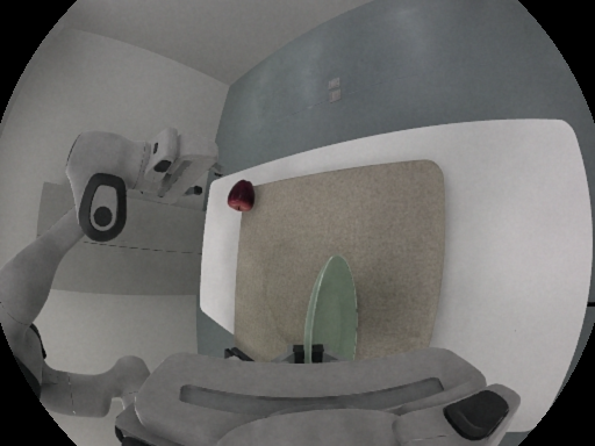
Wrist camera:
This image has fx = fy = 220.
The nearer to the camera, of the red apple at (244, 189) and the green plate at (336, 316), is the green plate.
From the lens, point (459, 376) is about 73 mm away.
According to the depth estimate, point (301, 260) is 403 mm from the camera.
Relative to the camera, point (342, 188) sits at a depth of 364 mm.
